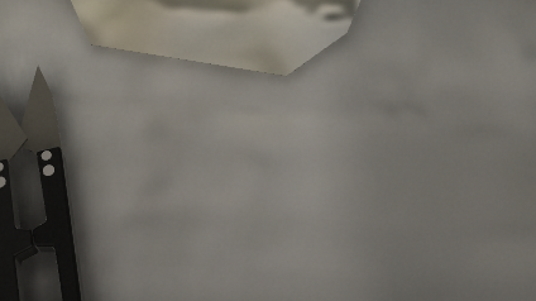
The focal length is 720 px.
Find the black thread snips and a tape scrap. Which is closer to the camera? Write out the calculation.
Black thread snips: pixel (10, 245), depth ≈ 21.3 cm
Tape scrap: pixel (152, 15), depth ≈ 26.4 cm
Compare the depths: 21.3 < 26.4
Answer: black thread snips
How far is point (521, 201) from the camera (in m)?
0.226
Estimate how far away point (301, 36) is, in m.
0.258
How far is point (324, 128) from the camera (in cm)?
24.1
